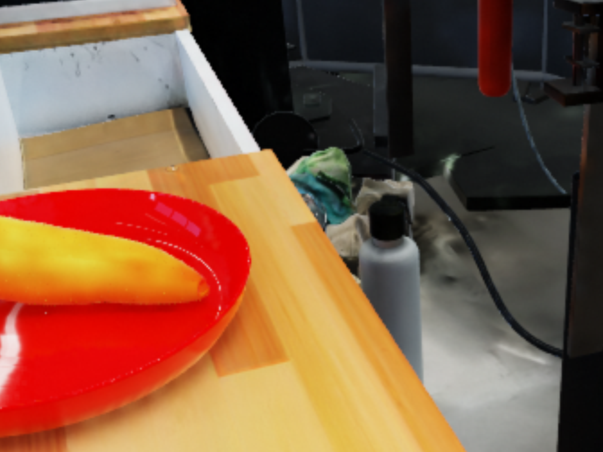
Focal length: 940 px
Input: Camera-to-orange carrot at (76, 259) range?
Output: Approximately 427 millimetres.
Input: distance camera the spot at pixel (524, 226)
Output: Approximately 1626 millimetres.
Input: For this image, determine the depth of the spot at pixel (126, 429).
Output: Approximately 367 millimetres.
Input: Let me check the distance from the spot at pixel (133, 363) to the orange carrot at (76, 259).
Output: Approximately 57 millimetres.
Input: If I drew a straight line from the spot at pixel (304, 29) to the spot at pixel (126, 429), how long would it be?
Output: Approximately 1964 millimetres.
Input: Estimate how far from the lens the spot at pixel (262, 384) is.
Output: Approximately 383 millimetres.
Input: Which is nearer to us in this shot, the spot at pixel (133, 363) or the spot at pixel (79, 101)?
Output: The spot at pixel (133, 363).
